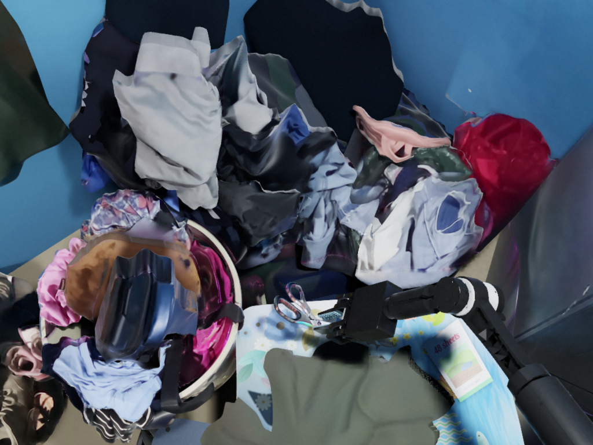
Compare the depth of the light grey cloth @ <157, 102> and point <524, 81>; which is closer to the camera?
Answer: the light grey cloth @ <157, 102>
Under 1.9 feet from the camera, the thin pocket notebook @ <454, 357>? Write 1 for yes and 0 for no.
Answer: 0
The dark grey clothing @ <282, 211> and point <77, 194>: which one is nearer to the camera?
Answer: the dark grey clothing @ <282, 211>
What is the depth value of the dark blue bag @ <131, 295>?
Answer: 3.8 feet
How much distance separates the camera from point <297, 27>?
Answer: 5.5 feet
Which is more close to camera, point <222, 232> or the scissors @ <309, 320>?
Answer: the scissors @ <309, 320>
